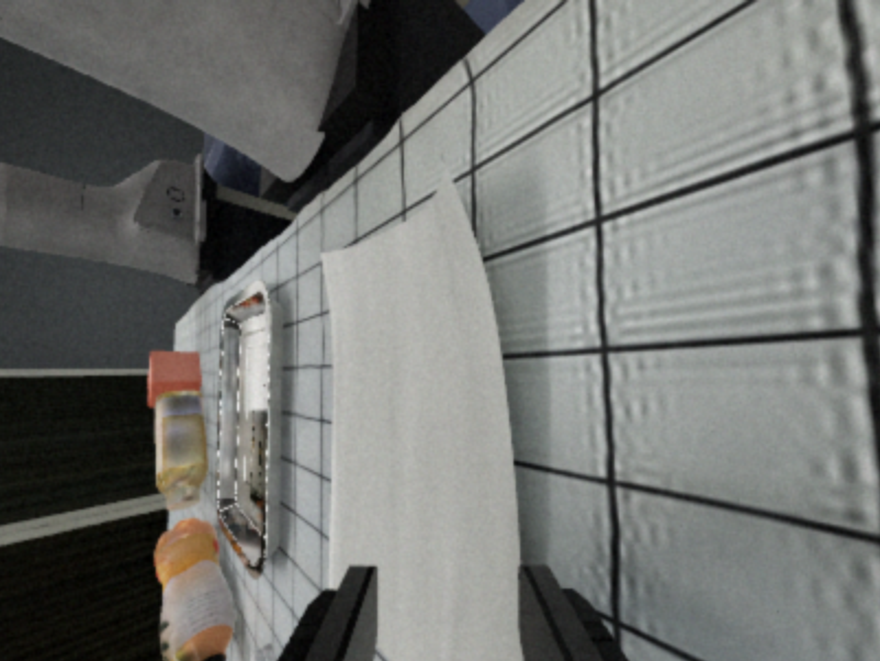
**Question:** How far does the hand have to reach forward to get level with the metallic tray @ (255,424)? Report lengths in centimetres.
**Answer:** Close to 26.2 centimetres.

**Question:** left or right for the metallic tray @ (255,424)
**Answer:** Left, judging by the image.

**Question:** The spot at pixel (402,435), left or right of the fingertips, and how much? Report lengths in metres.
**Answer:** Looks like 0.020 metres to the left.

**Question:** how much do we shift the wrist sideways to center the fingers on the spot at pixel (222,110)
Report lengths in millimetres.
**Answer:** 130 millimetres to the left, approximately.

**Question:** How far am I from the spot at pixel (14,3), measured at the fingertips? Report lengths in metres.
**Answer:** My estimate: 0.291 metres.

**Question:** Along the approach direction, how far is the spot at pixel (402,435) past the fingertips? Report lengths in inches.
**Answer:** Looks like 3.2 inches.

